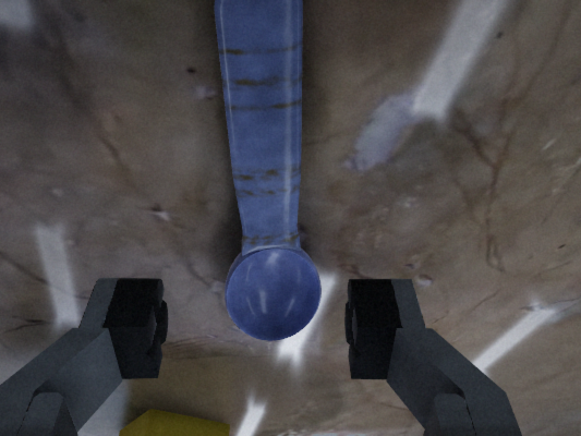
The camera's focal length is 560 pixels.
Estimate the real-world distance between the blue scoop at (268,188) and the surface at (280,298). Tell me briefly.
=> Best guess: 71 mm.
What is the distance between the camera and the surface at (379,305)? Answer in a sentence.
=> I'd say 123 mm.
The blue scoop at (268,188) is further than the surface at (142,24) by how much? Answer in a sentence.
=> It's 32 mm farther away.
How far into the scene is the surface at (280,298), counting from the camera? Answer in a sentence.
=> It's roughly 216 mm from the lens.
The surface at (300,376) vs the surface at (467,315), which is nearer the lens? Tell me briefly.
=> Closer: the surface at (467,315)
